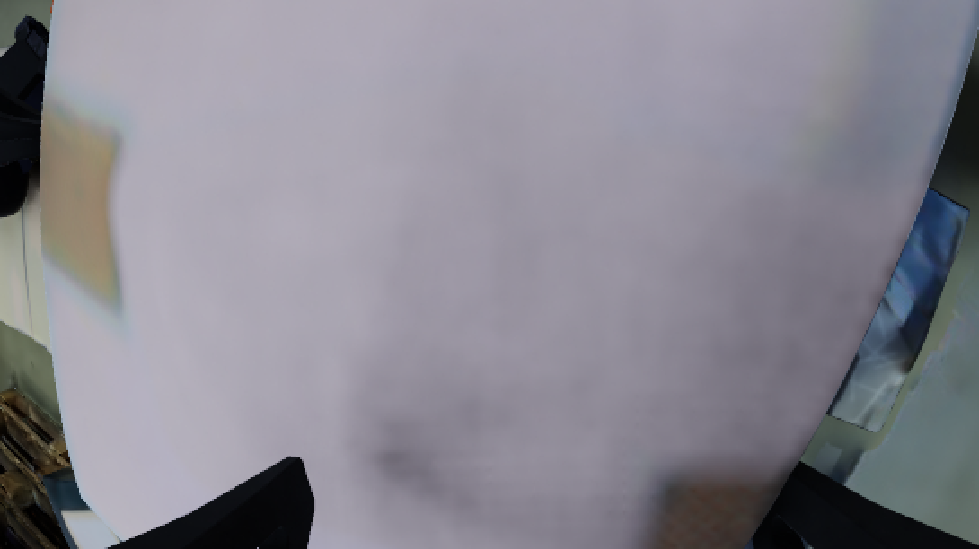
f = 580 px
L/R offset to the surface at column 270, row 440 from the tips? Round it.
Left by 6 cm
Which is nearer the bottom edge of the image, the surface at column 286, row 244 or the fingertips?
The fingertips
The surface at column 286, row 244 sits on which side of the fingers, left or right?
Left
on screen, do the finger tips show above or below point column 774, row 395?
Below
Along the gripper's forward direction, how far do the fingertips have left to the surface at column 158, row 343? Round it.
4 cm
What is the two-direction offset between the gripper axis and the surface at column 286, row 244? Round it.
Left by 5 cm; up by 4 cm
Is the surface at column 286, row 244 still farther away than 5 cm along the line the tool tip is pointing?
No
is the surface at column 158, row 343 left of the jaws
Yes
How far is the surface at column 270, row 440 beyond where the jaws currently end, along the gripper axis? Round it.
2 cm
